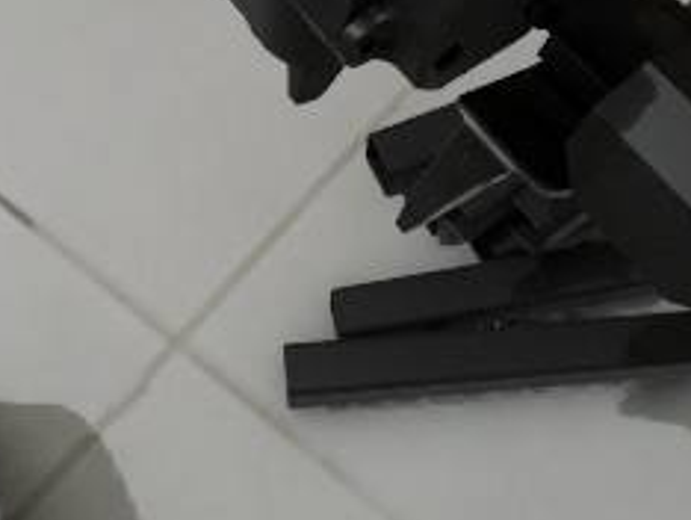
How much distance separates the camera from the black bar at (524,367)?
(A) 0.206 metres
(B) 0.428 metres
B
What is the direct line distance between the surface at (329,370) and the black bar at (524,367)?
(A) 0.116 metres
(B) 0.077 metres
B
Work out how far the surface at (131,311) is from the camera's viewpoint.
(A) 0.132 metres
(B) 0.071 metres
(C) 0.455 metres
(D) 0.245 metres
C
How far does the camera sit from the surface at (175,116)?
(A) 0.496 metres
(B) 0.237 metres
A
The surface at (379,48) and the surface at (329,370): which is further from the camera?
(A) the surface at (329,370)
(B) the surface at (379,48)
A
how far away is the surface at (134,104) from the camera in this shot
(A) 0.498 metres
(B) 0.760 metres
A
